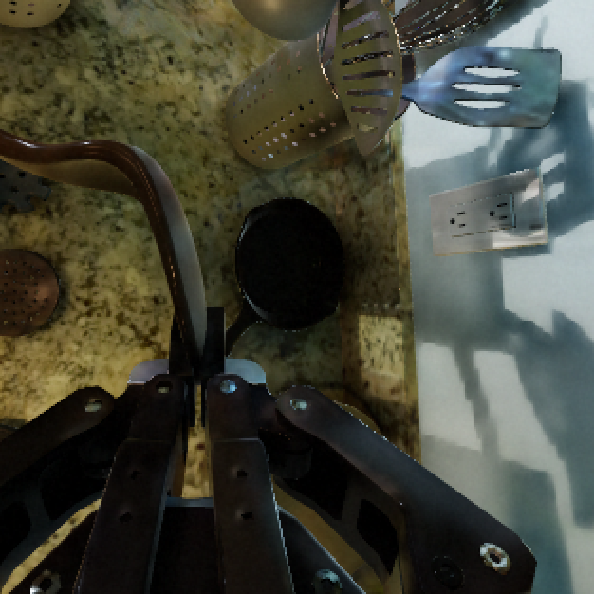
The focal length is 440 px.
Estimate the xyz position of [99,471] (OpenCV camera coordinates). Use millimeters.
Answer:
(-56, 44, 114)

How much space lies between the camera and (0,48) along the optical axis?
348 mm

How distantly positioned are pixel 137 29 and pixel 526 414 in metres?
0.550

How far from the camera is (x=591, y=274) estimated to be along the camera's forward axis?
417 millimetres

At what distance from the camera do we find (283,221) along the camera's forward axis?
55.3 cm

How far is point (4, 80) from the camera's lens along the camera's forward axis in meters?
0.352

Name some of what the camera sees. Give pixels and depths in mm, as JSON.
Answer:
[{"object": "metal slotted spatula", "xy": [534, 76], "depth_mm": 395}, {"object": "slotted metal utensil", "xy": [369, 143], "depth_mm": 331}]

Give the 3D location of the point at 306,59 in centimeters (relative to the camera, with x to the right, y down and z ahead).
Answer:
(-0.4, -21.6, 37.4)

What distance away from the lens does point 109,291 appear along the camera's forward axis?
425mm

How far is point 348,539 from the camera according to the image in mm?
119

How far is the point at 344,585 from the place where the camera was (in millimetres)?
89

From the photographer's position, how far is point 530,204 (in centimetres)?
43.8
